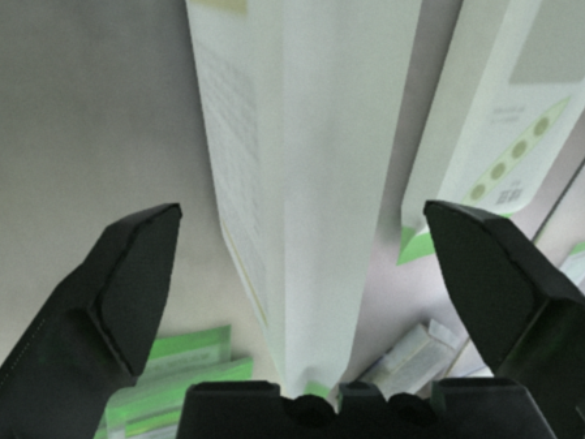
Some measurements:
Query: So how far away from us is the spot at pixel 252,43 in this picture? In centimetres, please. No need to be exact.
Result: Looks like 8 centimetres.
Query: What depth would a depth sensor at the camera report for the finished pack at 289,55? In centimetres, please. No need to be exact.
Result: Close to 7 centimetres.
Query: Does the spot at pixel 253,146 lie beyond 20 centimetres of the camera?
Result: no
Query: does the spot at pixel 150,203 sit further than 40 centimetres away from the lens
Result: no
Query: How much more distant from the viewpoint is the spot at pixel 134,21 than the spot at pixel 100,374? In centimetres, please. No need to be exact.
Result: Roughly 8 centimetres farther from the camera.
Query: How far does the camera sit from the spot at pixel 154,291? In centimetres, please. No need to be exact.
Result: It's about 9 centimetres away.
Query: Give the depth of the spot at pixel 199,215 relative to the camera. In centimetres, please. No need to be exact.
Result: Close to 22 centimetres.
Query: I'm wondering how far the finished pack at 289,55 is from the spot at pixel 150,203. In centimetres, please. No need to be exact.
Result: About 16 centimetres, straight-line.
